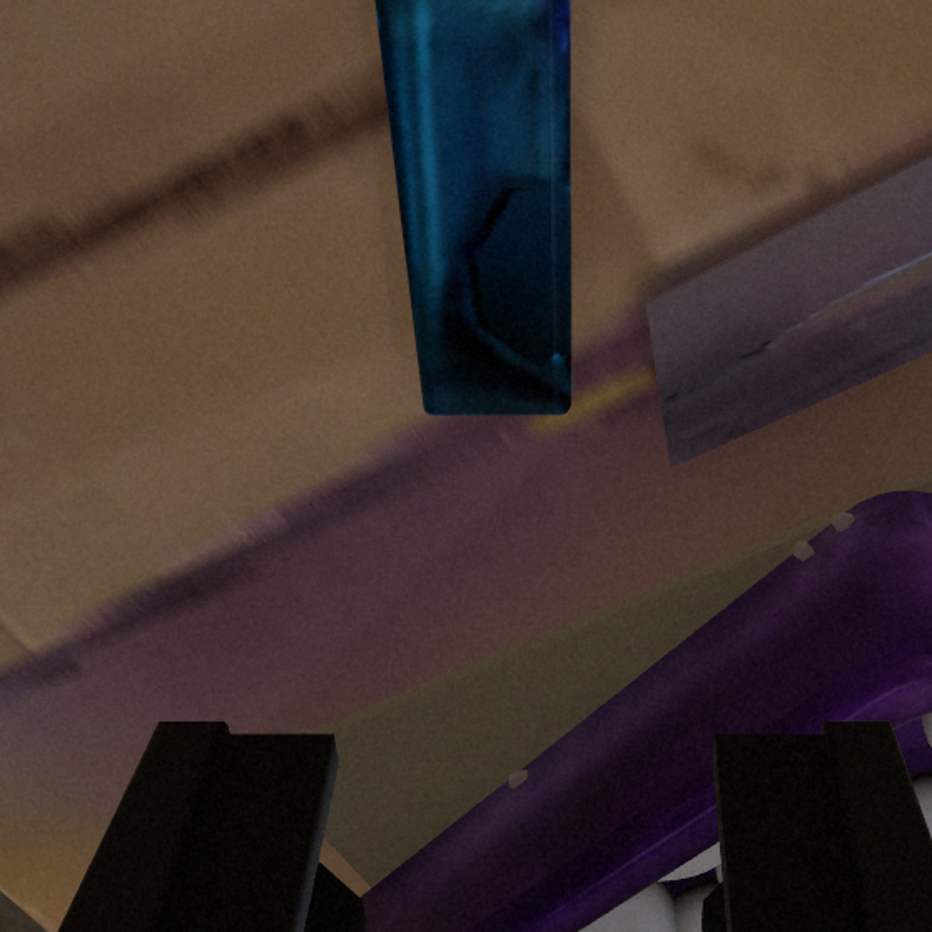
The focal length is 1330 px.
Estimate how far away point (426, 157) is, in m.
0.169
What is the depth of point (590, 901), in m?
0.194
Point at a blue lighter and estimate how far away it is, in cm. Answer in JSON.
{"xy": [510, 60], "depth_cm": 16.2}
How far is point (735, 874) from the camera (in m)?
0.082
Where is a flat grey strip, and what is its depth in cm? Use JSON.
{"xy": [717, 361], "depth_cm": 19.6}
